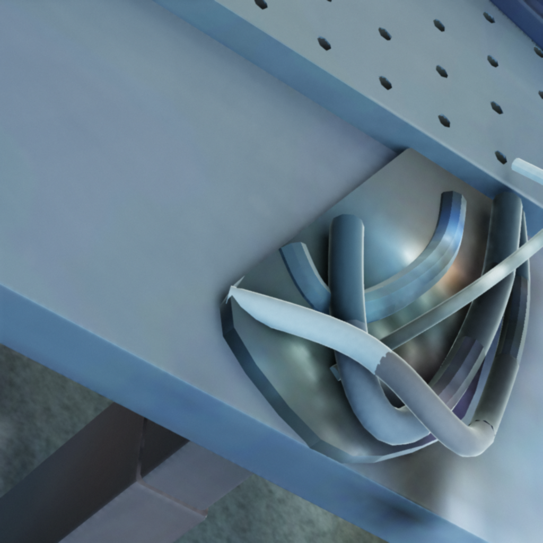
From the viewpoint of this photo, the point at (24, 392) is 1470 millimetres away.
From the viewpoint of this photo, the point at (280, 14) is 520 millimetres away.
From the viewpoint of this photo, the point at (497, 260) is 515 millimetres away.
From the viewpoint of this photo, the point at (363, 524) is 457 millimetres away.
